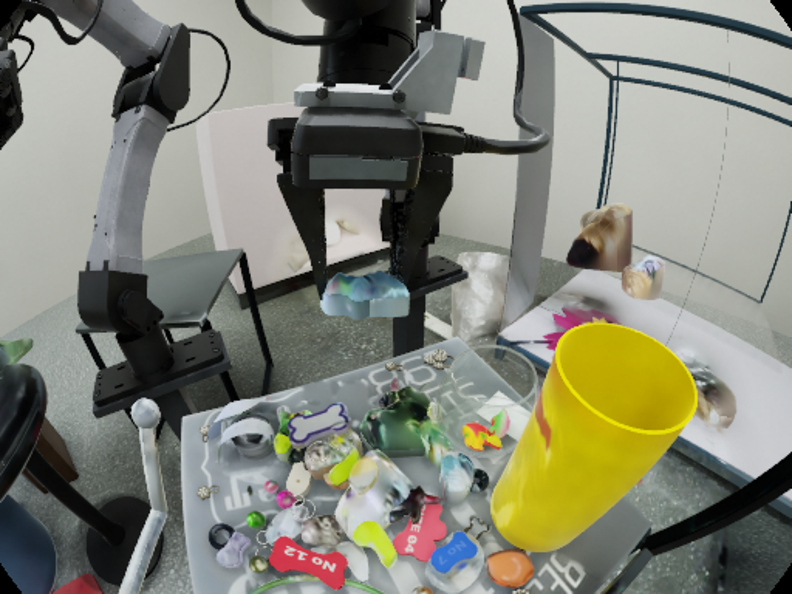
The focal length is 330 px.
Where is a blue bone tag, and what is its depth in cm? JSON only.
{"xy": [460, 543], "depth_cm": 18.4}
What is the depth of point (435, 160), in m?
0.154
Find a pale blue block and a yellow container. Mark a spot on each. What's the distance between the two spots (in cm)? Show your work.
Pale blue block: at (378, 285), depth ≈ 18.3 cm
Yellow container: at (539, 497), depth ≈ 15.0 cm
Offset in the image plane ≈ 15.1 cm
Depth offset = 18.3 - 15.0 = 3.3 cm
Total distance = √(offset in the image plane² + depth offset²) = √(15.1² + 3.3²) = 15.5 cm
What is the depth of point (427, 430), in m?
0.258
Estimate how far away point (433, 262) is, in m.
0.598
